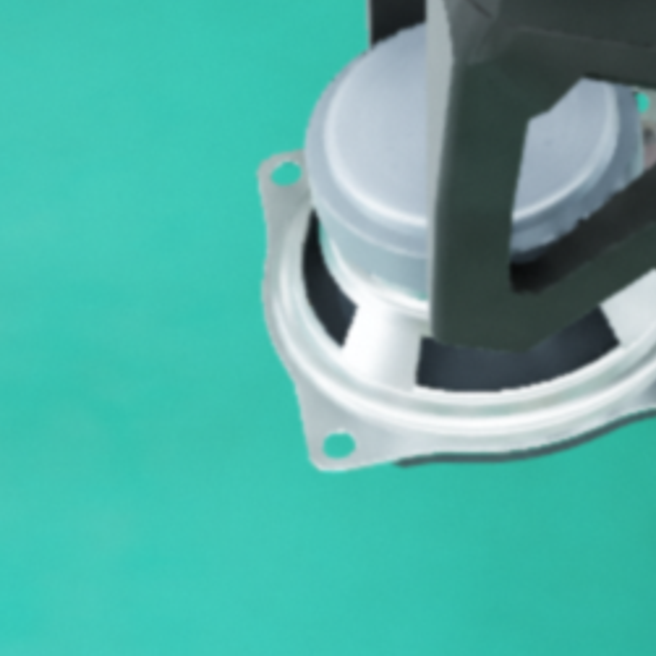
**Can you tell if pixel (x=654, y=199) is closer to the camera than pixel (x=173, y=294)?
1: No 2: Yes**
2

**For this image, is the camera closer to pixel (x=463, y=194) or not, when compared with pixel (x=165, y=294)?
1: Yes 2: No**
1

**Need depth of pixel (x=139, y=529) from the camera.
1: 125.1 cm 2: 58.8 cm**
2

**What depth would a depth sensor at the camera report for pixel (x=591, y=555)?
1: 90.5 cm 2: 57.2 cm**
2

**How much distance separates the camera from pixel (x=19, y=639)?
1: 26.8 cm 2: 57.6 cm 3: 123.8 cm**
2

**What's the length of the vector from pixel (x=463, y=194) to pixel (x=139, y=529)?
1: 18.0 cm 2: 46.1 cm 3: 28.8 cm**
1

